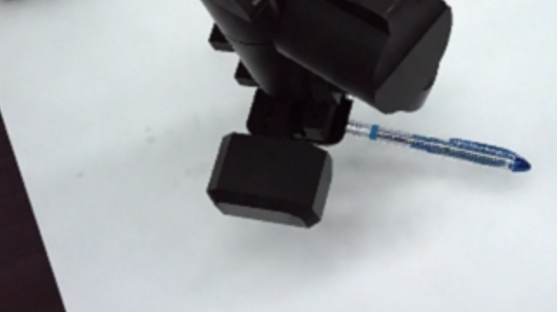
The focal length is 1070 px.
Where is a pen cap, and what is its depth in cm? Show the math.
Location: (479, 153)
Endpoints: (430, 144), (530, 164)
Size in pixels = sqrt((530 - 430)^2 + (164 - 144)^2) = 102 px
True size ≈ 6.3 cm
Distance from the camera = focal length * true size / size in pixels = 1070 * 6.3 / 102 = 66.1 cm
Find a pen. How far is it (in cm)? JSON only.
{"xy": [412, 141], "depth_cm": 66.9}
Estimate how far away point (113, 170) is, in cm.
69.8
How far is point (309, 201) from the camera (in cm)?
55.9
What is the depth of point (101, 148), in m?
0.70
